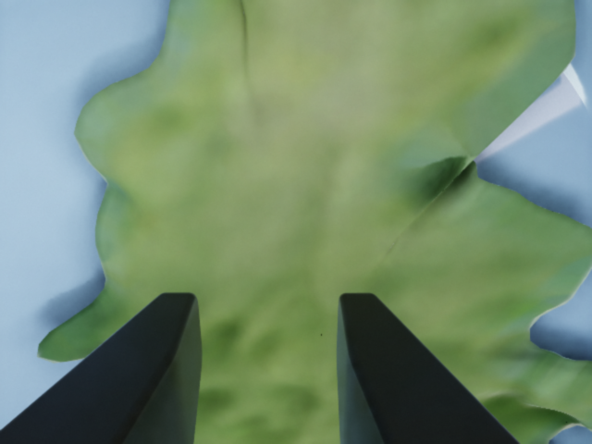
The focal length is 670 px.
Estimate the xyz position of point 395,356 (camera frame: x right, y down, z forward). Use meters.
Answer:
(0.009, 0.013, 0.062)

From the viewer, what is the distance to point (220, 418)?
133 millimetres

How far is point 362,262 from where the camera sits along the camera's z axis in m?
0.116

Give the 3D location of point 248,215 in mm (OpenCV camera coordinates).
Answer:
(-8, -1, 111)

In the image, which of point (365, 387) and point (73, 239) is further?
point (73, 239)

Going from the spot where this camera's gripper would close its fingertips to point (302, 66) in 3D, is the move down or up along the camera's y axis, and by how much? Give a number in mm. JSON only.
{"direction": "up", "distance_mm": 36}

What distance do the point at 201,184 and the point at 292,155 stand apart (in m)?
0.016

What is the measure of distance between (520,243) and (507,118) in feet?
0.081

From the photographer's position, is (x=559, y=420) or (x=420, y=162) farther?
(x=559, y=420)

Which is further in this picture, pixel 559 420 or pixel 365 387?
pixel 559 420

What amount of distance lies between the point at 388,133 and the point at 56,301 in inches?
2.86

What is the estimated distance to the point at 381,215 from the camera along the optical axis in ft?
0.366

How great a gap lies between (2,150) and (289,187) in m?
0.050

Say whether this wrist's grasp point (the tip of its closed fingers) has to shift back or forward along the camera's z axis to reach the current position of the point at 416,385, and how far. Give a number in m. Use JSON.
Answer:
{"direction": "back", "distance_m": 0.023}

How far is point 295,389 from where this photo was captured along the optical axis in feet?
0.430

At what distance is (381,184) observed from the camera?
10.9cm

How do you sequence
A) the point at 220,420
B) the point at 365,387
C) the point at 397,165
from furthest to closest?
1. the point at 220,420
2. the point at 397,165
3. the point at 365,387

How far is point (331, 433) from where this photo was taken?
0.136 meters

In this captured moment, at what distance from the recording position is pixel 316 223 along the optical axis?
0.367 feet

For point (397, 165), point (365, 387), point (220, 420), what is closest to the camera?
point (365, 387)

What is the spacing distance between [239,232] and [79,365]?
54mm

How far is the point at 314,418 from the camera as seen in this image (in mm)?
134

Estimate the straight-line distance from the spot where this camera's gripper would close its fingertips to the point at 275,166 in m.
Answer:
0.034

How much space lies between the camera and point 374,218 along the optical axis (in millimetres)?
112

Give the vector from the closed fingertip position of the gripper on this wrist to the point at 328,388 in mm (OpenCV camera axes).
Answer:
(10, 19, 48)

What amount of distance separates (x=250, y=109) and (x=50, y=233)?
0.047 meters

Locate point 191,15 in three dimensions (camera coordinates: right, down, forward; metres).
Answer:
(-0.015, -0.030, 0.098)
